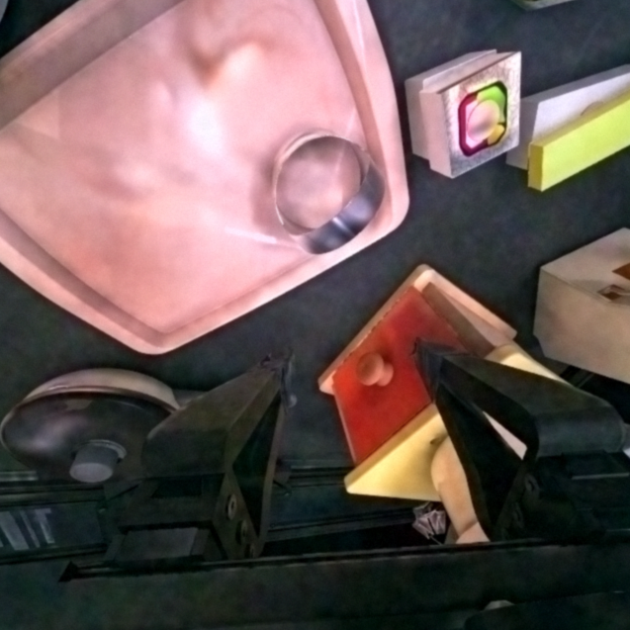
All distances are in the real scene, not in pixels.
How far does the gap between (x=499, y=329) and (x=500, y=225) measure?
0.11 m

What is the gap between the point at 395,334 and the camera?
0.745 feet

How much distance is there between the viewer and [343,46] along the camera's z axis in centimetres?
15.3

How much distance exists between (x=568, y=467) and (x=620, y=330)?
21.6cm

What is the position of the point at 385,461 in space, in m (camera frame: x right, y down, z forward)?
(0.049, 0.100, 0.189)

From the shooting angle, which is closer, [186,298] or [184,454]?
[184,454]

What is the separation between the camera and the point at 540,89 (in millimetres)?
182

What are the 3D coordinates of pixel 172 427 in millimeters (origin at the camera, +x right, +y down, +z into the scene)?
(-34, 29, 75)

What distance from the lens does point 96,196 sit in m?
0.18

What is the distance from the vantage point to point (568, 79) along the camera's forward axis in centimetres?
18.1

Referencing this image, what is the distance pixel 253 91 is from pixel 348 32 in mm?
51

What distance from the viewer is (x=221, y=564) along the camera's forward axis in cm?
5.5

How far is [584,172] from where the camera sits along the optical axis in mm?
216

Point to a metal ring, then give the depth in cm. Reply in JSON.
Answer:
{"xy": [373, 190], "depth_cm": 13.3}

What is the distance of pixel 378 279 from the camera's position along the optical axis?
23.9cm

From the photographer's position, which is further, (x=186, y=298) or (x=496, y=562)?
(x=186, y=298)

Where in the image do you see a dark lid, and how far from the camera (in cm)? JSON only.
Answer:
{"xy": [93, 446], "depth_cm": 22.1}

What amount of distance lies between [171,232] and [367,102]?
0.434ft

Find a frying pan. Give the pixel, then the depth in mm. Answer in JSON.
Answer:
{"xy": [144, 384], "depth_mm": 228}

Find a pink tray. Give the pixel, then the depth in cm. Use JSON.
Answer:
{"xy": [78, 144], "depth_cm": 16.4}

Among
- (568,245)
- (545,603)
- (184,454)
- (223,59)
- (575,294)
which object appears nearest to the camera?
(545,603)
